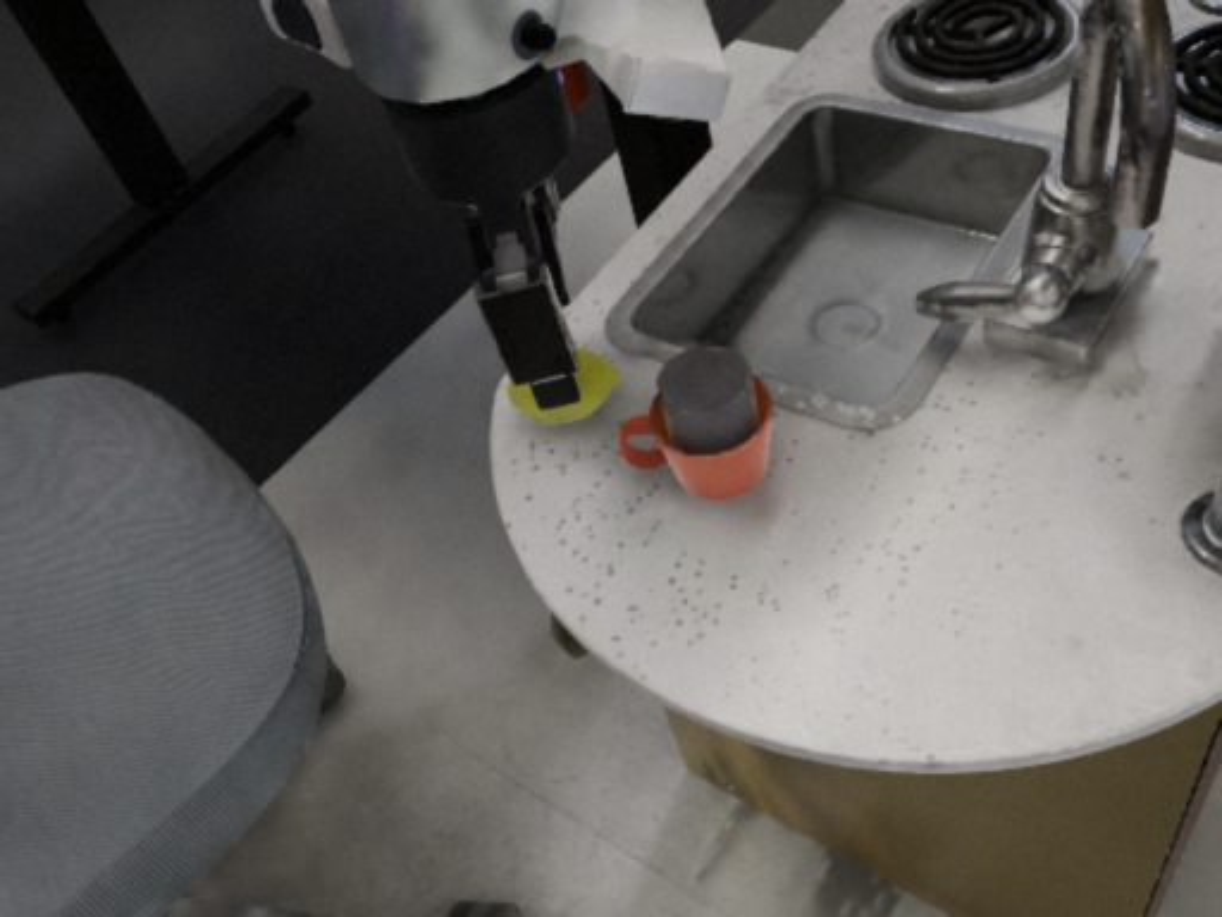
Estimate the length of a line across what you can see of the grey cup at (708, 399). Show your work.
Real size: about 4.2 cm
Opposite edges: (661, 407), (753, 392)
Size in pixels = sqrt((753 - 661)^2 + (407 - 392)^2) = 93 px
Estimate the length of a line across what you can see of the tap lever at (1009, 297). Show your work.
Real size: about 6.7 cm
Opposite edges: (943, 321), (1083, 271)
Size in pixels = sqrt((1083 - 943)^2 + (321 - 271)^2) = 149 px
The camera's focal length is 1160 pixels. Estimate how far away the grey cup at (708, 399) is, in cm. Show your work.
Distance from the camera = focal length * real size / size in pixels = 1160 * 4.2 / 93 = 52.4 cm
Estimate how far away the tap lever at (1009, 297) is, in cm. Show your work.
Distance from the camera = focal length * real size / size in pixels = 1160 * 6.7 / 149 = 52.2 cm
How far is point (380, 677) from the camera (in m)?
1.22
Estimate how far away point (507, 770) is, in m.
1.11
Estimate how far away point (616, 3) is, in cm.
45.0
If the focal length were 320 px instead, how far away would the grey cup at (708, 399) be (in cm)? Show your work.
Distance from the camera = focal length * real size / size in pixels = 320 * 4.2 / 93 = 14.5 cm
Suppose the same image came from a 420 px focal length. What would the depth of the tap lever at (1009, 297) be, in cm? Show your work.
Distance from the camera = focal length * real size / size in pixels = 420 * 6.7 / 149 = 18.9 cm
